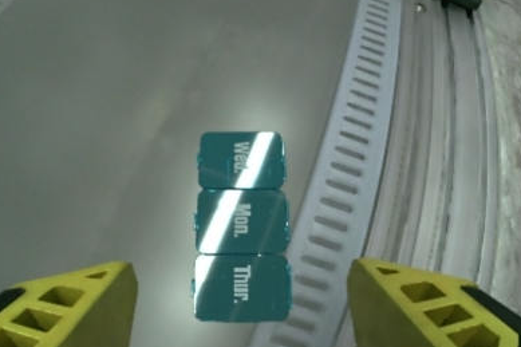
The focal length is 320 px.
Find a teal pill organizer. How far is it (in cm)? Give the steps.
Pixel: (240, 247)
Endpoints: (194, 227), (289, 227)
Apparent size = 289 - 194 = 95 px
Real size ≈ 4.0 cm
Distance from the camera = focal length · real size / apparent size = 320 · 4.0 / 95 = 13.5 cm
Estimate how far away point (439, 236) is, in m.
0.161
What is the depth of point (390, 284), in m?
0.070
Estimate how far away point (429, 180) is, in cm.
16.9
